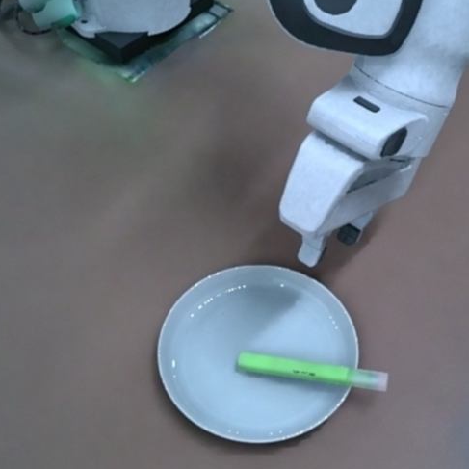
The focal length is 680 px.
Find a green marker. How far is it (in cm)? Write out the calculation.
Location: (254, 363)
Edges: (238, 360), (346, 376)
Span in pixels = √((346 − 238)² + (376 − 360)²) = 109 px
Actual span ≈ 10.1 cm
Depth = focal length × actual span ÷ span in pixels = 680 × 10.1 ÷ 109 = 63.0 cm
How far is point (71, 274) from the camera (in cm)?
68.2
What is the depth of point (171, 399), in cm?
59.1
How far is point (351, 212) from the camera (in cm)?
57.0
